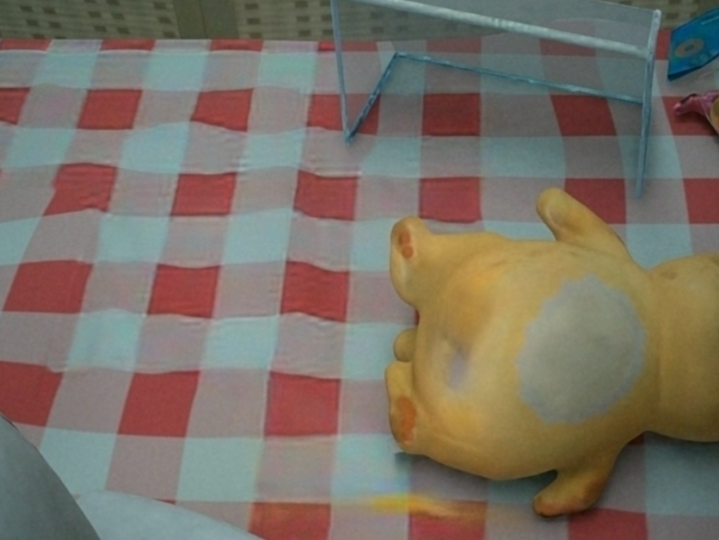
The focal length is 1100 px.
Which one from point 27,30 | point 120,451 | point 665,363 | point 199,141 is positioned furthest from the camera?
point 27,30

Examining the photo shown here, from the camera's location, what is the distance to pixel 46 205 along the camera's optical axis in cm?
73.0

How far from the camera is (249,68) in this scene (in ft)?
2.673

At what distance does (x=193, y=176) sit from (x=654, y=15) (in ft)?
1.026

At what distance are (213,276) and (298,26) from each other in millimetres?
464

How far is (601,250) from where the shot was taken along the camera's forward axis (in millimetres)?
552

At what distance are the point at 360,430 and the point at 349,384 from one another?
3.1cm

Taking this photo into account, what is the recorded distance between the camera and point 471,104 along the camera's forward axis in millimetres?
777

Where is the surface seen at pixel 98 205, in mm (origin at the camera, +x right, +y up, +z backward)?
(-172, 43, -728)

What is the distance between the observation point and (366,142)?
2.482 ft

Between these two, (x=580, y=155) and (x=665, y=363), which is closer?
(x=665, y=363)

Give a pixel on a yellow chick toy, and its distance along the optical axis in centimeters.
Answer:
(573,332), 51.1 centimeters

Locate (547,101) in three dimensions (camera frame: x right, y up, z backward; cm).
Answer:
(13.2, 11.9, -77.6)

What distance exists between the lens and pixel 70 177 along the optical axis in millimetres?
746

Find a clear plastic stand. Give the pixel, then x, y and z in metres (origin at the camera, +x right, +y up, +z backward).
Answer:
(411, 3), at (0.031, 0.157, -0.651)

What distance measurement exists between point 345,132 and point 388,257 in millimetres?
108

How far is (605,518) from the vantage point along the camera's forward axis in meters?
0.563

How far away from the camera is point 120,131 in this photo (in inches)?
30.52
